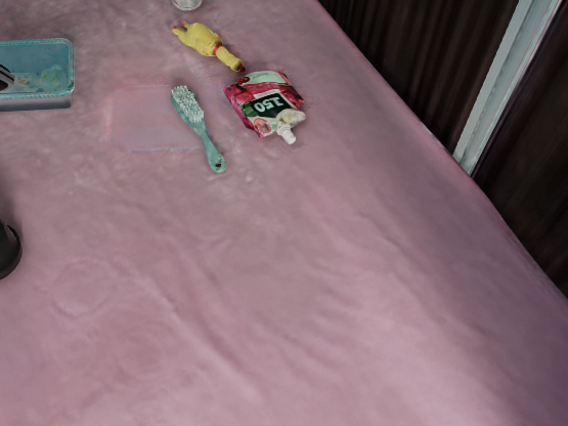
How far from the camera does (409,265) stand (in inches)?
30.60

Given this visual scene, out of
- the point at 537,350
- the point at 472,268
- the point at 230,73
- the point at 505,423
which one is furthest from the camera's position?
the point at 230,73

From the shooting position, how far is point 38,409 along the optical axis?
0.671 meters

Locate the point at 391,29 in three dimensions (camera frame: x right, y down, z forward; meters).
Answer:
(0.185, -0.317, 1.016)

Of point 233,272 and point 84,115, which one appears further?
point 84,115

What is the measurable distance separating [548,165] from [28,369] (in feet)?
2.411

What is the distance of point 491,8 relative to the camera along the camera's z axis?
796 millimetres

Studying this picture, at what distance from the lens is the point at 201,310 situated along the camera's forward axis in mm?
737

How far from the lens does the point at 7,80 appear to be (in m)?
0.729

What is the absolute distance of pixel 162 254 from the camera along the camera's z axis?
77.4 centimetres

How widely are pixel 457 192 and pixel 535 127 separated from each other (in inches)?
5.38

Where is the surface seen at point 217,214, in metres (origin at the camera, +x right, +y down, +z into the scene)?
(-0.090, 0.002, 0.809)

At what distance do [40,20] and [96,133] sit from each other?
0.270 m

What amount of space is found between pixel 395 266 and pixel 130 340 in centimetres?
34.5

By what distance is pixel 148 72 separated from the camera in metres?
0.940

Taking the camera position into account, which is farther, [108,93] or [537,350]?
[108,93]

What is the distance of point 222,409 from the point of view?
67.7 cm
